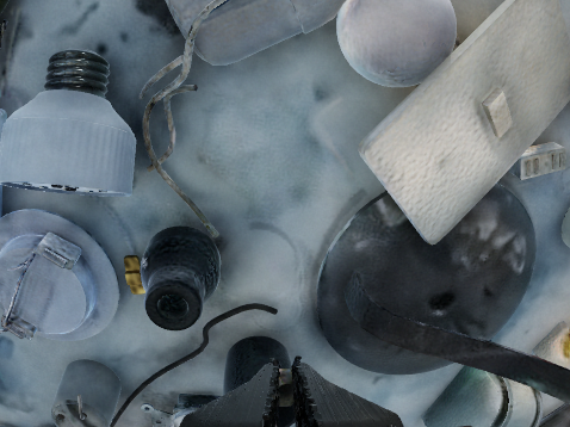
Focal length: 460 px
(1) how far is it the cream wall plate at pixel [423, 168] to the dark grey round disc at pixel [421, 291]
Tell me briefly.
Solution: About 8.0 cm.
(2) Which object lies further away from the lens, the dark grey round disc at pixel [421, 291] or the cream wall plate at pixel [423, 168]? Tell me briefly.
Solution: I think the dark grey round disc.
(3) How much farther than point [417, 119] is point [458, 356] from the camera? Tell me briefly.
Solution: Estimated 2.7 cm.
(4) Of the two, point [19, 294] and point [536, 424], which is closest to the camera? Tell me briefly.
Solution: The closer one is point [19, 294].
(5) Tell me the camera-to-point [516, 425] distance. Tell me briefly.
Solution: Roughly 23.9 cm from the viewpoint.
